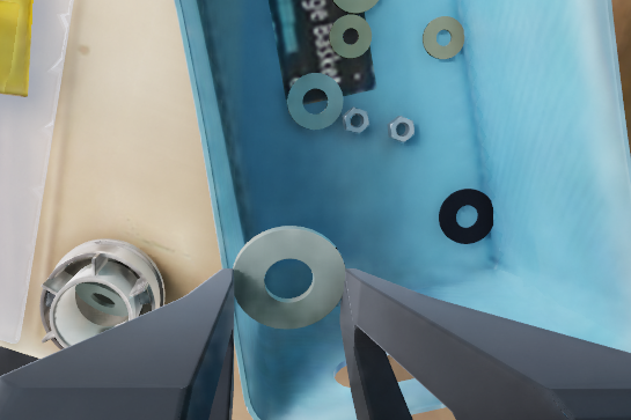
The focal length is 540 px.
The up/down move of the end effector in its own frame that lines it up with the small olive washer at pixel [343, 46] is 4.0 centimetres up.
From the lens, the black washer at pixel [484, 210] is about 23.6 centimetres away.
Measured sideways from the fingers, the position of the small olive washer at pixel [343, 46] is 3.2 centimetres right.
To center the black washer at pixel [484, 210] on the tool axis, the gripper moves 9.5 centimetres right and 2.6 centimetres down.
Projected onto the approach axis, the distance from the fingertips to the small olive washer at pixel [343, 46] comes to 12.6 centimetres.
